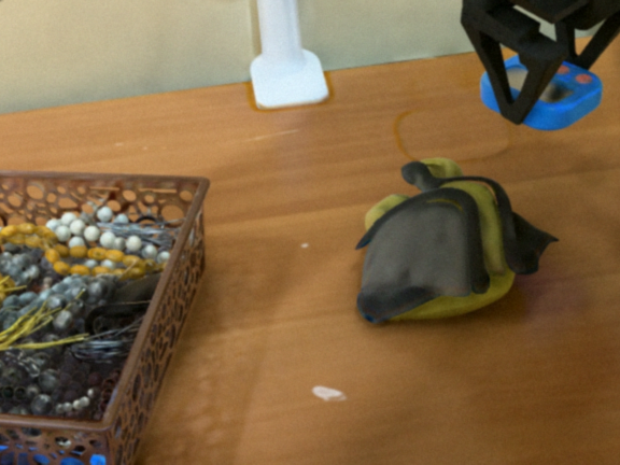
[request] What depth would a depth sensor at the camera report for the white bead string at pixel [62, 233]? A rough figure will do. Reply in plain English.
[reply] The white bead string at pixel [62, 233] sits about 82 centimeters away.
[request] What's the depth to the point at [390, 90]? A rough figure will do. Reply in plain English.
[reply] Around 101 centimeters.
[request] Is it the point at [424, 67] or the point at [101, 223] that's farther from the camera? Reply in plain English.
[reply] Farther: the point at [424, 67]
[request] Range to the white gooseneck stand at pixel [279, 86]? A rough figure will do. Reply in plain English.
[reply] It's roughly 102 centimeters from the lens.
